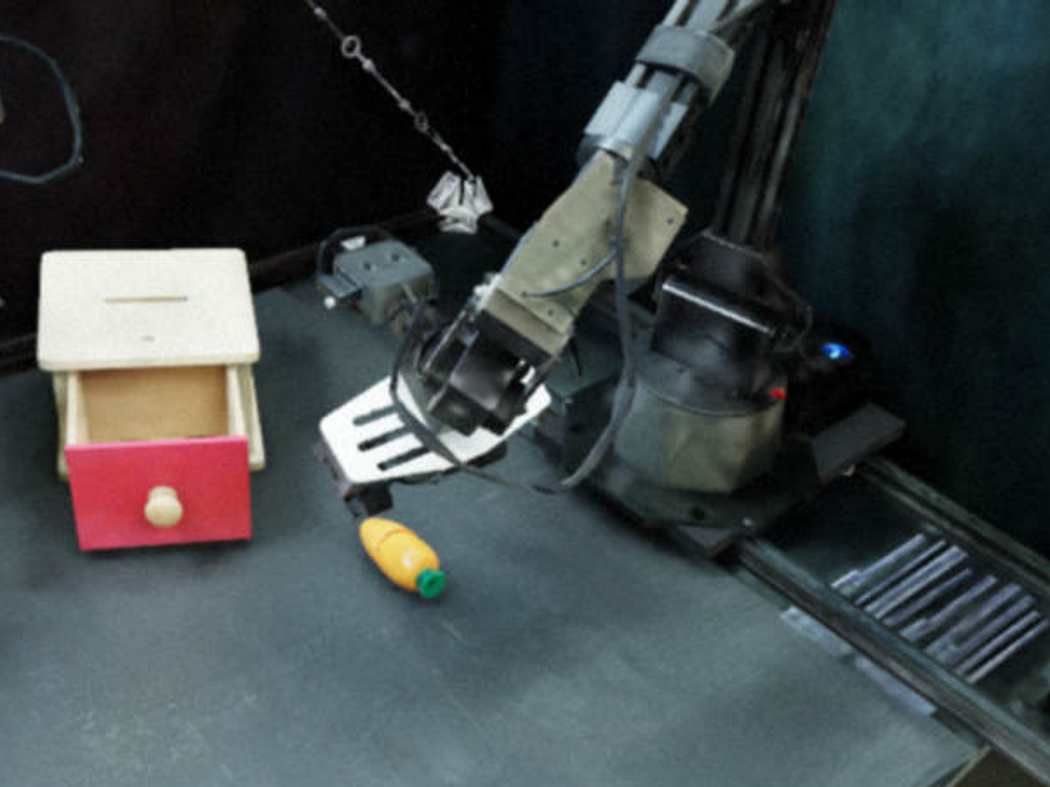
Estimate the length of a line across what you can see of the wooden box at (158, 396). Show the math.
True span: about 14.0 cm
Edges: (55, 401), (255, 392)
Apparent span = sqrt((255 - 55)^2 + (401 - 392)^2) = 200 px
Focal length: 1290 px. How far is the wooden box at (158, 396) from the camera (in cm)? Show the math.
Distance from the camera = focal length * true span / apparent span = 1290 * 14.0 / 200 = 90.3 cm
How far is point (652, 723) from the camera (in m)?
0.852
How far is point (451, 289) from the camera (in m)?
1.238
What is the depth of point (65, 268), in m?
0.976
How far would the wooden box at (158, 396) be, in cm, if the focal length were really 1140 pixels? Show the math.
Distance from the camera = focal length * true span / apparent span = 1140 * 14.0 / 200 = 79.8 cm
